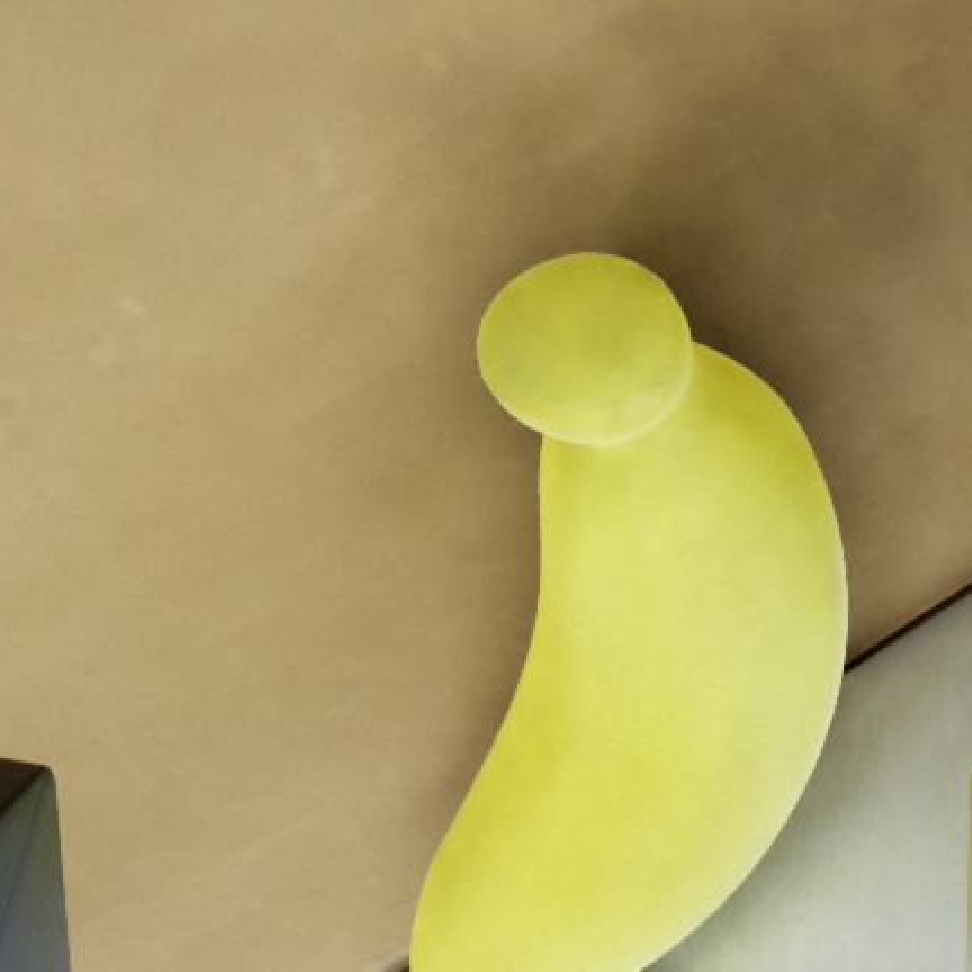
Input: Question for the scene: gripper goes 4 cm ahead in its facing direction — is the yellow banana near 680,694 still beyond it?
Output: Yes
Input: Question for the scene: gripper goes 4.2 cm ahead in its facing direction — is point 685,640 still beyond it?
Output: Yes
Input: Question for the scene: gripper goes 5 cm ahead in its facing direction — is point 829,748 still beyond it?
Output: Yes
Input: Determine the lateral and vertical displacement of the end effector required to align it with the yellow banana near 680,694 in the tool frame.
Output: The sideways and vertical offset from the gripper's axis to the yellow banana near 680,694 is 0.8 cm right and 1.5 cm down.
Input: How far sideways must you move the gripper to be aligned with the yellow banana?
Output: For the fingers to line up with the yellow banana, the hand should shift 0.8 cm right.
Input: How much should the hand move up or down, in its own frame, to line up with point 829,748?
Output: The TCP, moving up or down in the end effector's frame to center on point 829,748, needs to go 3.5 cm down.
